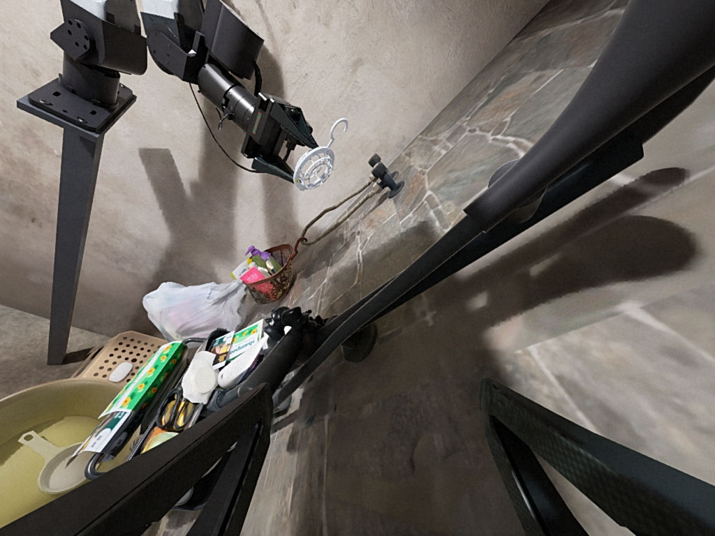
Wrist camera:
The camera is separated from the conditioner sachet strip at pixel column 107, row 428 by 36.7 cm.
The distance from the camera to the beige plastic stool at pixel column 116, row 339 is 102.8 cm.
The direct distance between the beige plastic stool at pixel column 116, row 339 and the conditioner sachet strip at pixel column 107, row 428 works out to 98.5 cm.
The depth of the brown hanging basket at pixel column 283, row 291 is 68.9 cm.
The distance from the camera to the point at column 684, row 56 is 8.0 cm.
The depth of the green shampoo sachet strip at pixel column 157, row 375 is 43.5 cm.
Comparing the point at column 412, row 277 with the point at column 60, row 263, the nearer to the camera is the point at column 412, row 277.
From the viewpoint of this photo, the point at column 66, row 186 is 49.0 cm away.
